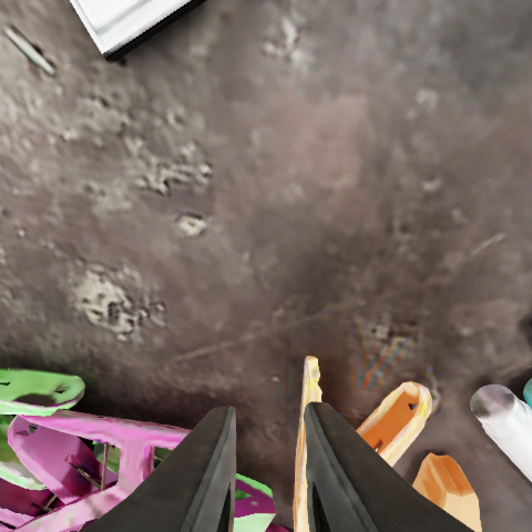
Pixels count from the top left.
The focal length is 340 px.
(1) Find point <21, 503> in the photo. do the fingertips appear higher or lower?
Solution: Higher.
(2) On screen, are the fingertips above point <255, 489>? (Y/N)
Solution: Y.
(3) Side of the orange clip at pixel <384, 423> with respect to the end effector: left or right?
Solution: Right.
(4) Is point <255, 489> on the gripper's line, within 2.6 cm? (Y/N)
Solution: N.
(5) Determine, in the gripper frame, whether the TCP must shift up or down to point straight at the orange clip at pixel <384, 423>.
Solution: Down.
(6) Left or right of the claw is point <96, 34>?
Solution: Left.
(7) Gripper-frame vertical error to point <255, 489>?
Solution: 3.8 cm down.
